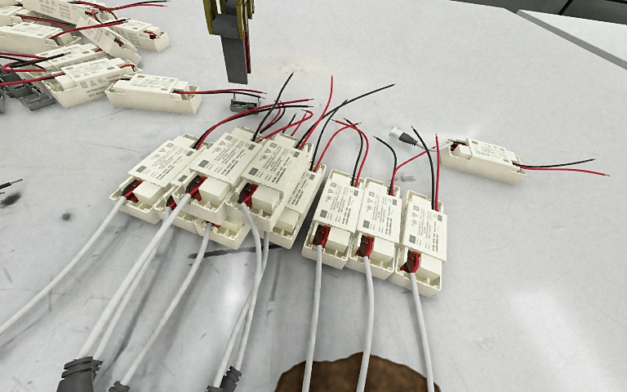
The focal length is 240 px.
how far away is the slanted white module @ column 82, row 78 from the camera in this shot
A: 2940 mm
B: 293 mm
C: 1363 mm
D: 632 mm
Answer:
B
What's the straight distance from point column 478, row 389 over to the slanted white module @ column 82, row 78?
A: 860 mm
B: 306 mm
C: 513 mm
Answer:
C
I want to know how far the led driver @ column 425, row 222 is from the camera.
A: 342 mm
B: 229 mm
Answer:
B
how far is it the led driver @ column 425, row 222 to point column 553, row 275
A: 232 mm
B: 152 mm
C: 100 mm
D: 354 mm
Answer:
B
